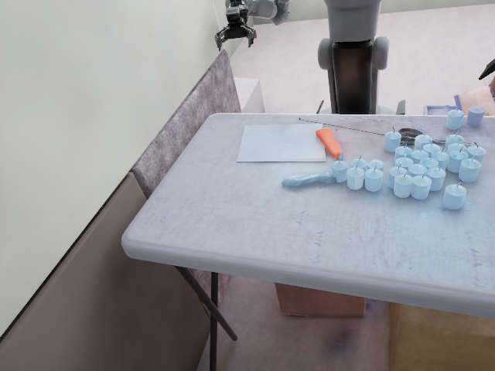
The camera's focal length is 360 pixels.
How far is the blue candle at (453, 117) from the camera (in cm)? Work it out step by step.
Real size: about 5.3 cm
Opposite edges: (450, 129), (457, 109)
Size in the image = sqrt((457 - 450)^2 + (129 - 109)^2) = 21 px
Distance from the camera = focal length * real size / size in the image = 360 * 5.3 / 21 = 90.9 cm
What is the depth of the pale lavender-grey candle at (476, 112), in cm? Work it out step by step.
Real size: about 5.2 cm
Opposite edges: (473, 125), (478, 105)
Size in the image = sqrt((478 - 473)^2 + (125 - 105)^2) = 21 px
Distance from the camera = focal length * real size / size in the image = 360 * 5.2 / 21 = 89.1 cm
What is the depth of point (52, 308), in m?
0.715
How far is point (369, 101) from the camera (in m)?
1.640
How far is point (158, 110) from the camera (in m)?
1.028
